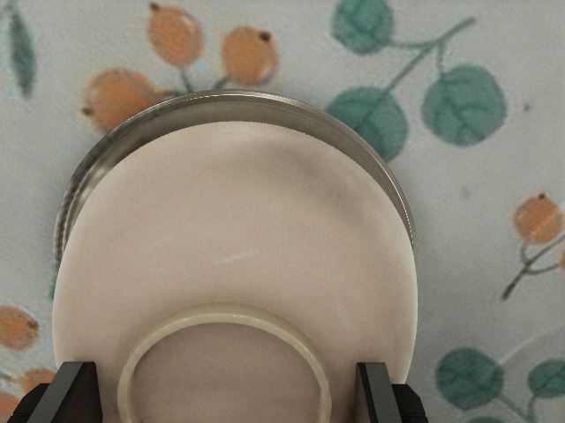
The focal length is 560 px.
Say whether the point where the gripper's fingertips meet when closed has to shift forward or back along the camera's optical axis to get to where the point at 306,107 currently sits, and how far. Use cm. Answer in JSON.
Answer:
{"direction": "forward", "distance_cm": 5.4}

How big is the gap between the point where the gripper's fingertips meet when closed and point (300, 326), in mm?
27

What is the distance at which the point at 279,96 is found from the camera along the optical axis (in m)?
0.20

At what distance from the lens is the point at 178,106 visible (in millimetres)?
195

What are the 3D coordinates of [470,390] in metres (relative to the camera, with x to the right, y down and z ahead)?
(0.087, 0.083, 0.259)

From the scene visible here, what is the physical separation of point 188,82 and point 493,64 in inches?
4.50

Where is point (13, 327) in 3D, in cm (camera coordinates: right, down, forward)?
(-11.7, 5.1, 24.4)

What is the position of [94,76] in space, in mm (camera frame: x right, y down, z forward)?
(-70, -50, 208)

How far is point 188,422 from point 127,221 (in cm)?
5.5

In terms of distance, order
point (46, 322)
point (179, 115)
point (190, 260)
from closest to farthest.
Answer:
point (190, 260)
point (179, 115)
point (46, 322)

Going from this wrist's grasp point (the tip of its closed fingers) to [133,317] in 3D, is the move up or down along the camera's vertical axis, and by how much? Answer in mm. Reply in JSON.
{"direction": "up", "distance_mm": 21}

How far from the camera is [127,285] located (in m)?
0.13

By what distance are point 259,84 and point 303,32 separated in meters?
0.03

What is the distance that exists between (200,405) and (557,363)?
184 millimetres

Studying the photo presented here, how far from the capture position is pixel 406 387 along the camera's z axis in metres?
0.13

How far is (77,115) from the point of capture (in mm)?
213

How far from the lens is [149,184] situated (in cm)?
14.7

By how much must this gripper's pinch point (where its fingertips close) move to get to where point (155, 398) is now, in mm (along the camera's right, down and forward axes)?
(-18, 2, 1)

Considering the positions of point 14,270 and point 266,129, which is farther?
point 14,270

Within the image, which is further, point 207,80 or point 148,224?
point 207,80

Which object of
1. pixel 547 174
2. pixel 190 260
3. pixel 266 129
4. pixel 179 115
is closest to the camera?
pixel 190 260

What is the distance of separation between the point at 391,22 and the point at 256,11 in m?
0.05

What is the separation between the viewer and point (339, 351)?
138 millimetres

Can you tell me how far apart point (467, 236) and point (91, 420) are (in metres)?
0.16

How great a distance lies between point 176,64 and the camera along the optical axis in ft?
0.68

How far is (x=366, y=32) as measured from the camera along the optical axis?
0.668 feet
